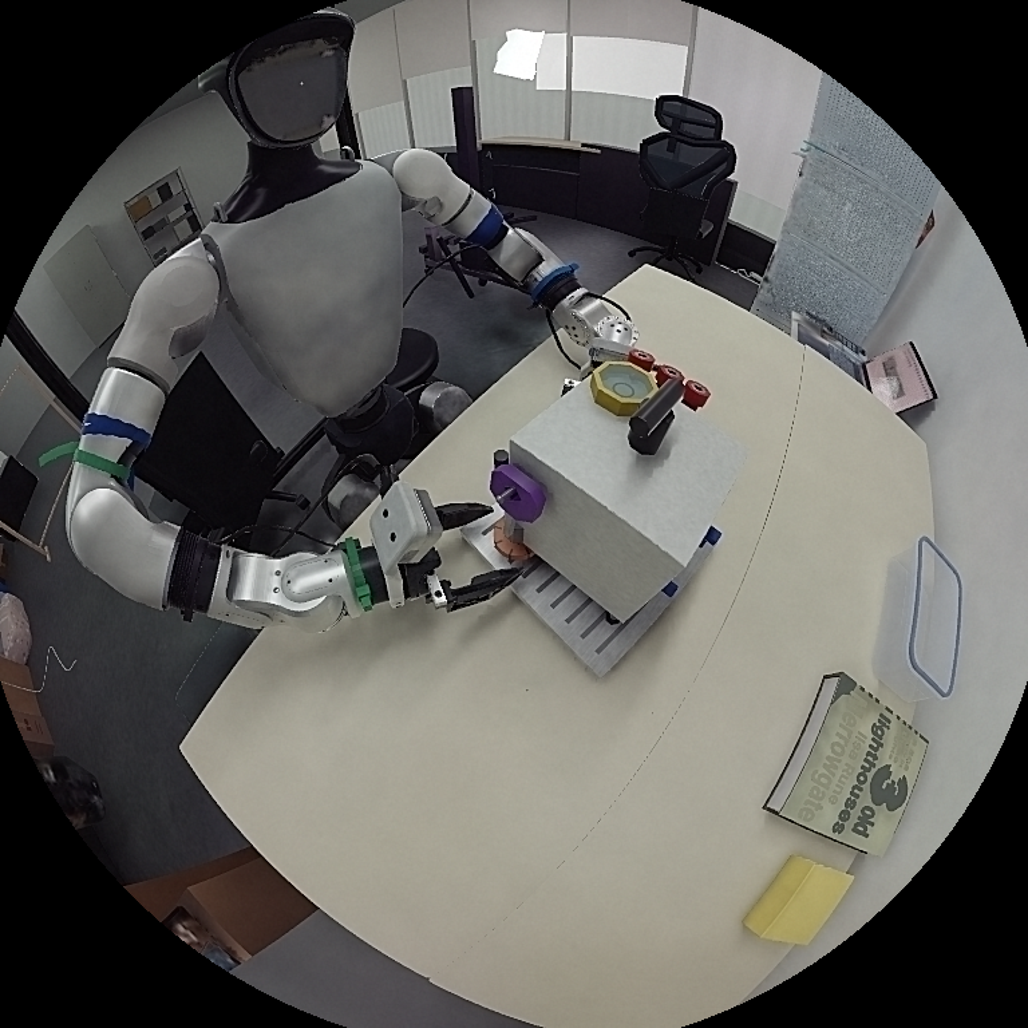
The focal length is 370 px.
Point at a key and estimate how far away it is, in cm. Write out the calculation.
Pixel: (526, 505)
Edges: (509, 464), (526, 521)
Apparent span = √((526 - 509)² + (521 - 464)²) = 59 px
Real span ≈ 4.0 cm
Depth = focal length × real span / apparent span = 370 × 4.0 / 59 = 25.1 cm
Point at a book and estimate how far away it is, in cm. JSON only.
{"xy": [851, 747], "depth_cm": 22.3}
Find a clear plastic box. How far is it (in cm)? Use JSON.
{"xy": [922, 600], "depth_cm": 25.0}
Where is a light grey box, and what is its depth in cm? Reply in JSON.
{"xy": [600, 498], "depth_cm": 21.0}
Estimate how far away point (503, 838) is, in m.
0.247
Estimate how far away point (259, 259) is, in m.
0.203
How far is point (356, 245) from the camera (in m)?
0.265
